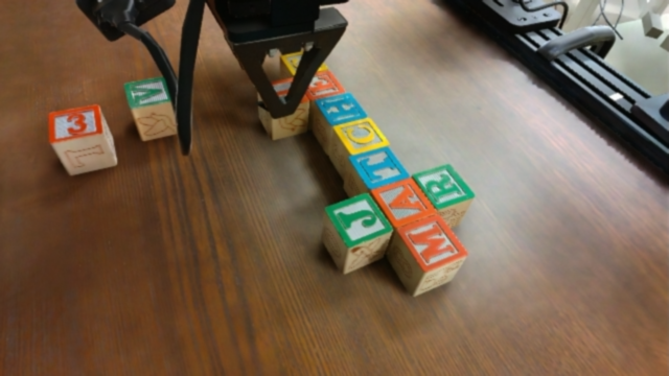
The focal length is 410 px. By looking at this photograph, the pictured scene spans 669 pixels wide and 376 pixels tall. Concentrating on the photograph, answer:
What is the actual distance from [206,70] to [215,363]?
0.250 metres

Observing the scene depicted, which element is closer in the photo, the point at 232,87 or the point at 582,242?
the point at 582,242

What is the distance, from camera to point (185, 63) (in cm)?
14.3

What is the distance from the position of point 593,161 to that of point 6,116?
0.448 metres

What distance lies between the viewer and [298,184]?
28.7cm

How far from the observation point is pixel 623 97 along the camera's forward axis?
0.369m

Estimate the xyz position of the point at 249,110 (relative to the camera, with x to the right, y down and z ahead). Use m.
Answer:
(-0.068, -0.062, 0.332)

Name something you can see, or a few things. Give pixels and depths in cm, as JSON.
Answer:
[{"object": "letter block", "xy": [358, 179], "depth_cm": 26.0}, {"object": "wooden block", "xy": [89, 144], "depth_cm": 26.1}]

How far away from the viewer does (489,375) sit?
21.6cm

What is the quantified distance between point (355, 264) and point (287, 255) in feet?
0.136

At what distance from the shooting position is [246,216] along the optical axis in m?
0.265

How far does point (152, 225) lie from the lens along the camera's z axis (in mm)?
255

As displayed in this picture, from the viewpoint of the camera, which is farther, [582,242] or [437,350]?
[582,242]

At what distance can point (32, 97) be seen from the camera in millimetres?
317

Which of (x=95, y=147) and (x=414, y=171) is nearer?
(x=95, y=147)

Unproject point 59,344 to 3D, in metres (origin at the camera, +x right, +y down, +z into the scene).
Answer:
(-0.136, 0.077, 0.205)

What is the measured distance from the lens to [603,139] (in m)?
0.352
